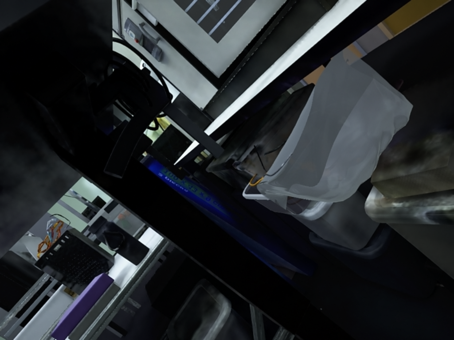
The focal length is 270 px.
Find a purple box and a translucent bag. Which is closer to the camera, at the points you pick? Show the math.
Purple box: pixel (84, 305), depth ≈ 98.5 cm
Translucent bag: pixel (340, 106), depth ≈ 41.3 cm
Depths: 41.3 < 98.5
Closer to the camera: translucent bag
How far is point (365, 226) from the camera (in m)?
0.839
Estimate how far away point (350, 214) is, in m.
0.817
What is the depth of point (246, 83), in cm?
99.0
